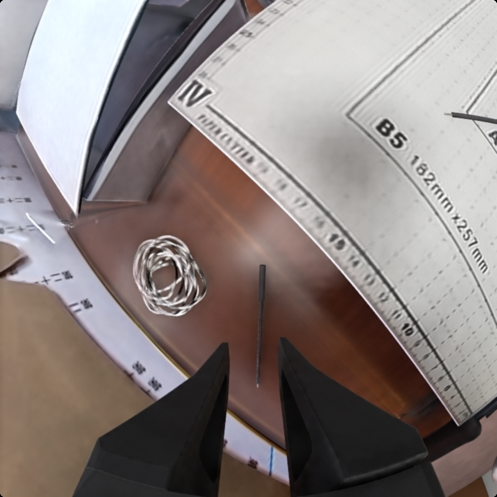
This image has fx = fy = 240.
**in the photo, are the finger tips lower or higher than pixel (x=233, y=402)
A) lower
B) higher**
B) higher

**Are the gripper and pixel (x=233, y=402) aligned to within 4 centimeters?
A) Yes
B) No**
B) No

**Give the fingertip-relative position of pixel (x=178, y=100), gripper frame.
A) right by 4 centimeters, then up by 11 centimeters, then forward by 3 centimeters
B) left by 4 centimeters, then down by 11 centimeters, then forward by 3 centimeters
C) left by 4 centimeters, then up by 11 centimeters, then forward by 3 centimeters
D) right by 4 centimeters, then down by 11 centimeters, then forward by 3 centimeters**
C) left by 4 centimeters, then up by 11 centimeters, then forward by 3 centimeters

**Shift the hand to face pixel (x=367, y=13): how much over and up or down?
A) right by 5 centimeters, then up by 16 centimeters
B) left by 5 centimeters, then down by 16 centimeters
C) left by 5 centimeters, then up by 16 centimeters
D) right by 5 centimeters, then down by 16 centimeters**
A) right by 5 centimeters, then up by 16 centimeters

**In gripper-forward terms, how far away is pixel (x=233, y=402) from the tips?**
3 centimeters

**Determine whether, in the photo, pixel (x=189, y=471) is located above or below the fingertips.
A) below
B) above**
A) below

